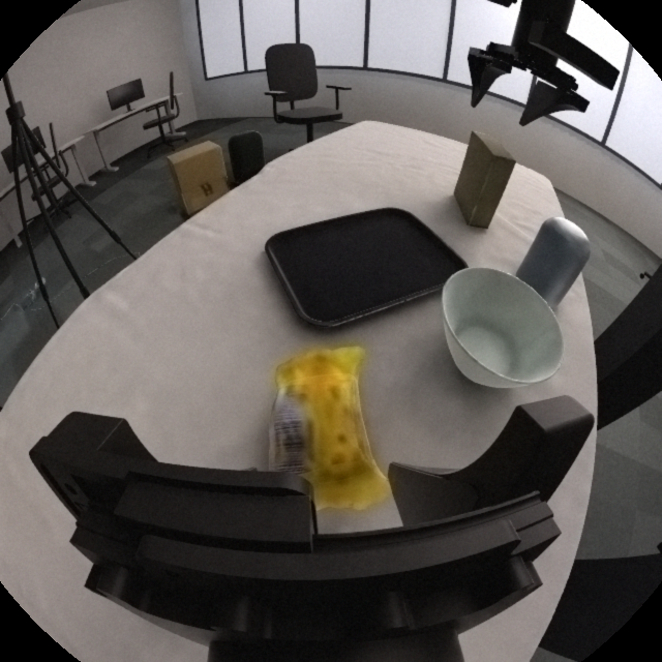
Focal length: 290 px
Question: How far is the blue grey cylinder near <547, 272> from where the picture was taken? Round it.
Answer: 0.25m

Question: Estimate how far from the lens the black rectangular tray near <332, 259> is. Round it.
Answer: 0.31m

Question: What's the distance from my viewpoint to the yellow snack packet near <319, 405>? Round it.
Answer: 0.18m

